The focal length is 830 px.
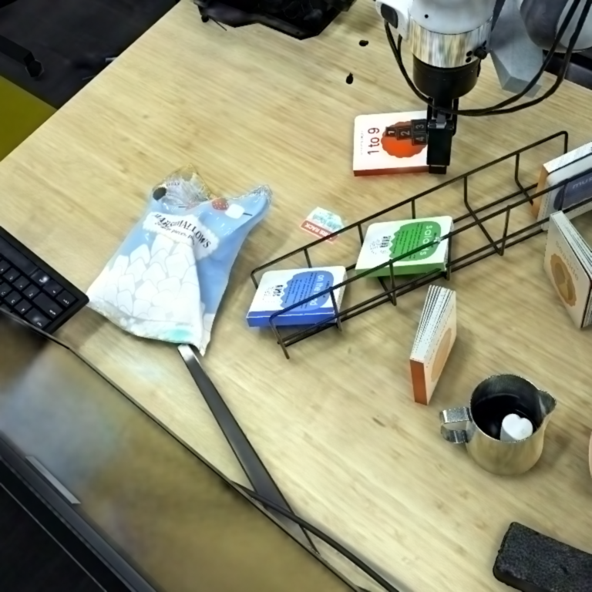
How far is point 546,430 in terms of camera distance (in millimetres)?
838

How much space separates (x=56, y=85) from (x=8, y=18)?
382 mm

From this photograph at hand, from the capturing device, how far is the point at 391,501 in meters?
0.828

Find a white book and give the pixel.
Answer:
[576, 281]

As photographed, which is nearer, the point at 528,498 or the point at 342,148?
the point at 528,498

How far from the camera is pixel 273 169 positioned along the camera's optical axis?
107.5 cm

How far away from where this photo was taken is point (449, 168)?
102.7cm

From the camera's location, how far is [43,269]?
97.7 cm

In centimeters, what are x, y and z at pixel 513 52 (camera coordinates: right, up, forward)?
(22.8, 25.4, 87.2)

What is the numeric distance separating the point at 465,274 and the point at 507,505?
0.266m

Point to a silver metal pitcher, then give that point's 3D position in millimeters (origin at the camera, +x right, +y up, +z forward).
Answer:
[486, 417], at (195, -124, 854)

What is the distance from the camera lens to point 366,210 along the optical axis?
1.016 m

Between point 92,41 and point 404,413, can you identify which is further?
point 92,41

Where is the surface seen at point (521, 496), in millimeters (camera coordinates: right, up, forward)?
(219, -195, 808)

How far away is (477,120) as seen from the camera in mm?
1058

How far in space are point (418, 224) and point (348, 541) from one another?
14.35 inches

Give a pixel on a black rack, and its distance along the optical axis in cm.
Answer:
[565, 183], 85.5 cm

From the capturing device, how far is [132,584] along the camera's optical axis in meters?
0.329

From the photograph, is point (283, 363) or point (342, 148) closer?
point (283, 363)

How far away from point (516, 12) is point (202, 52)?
0.489m
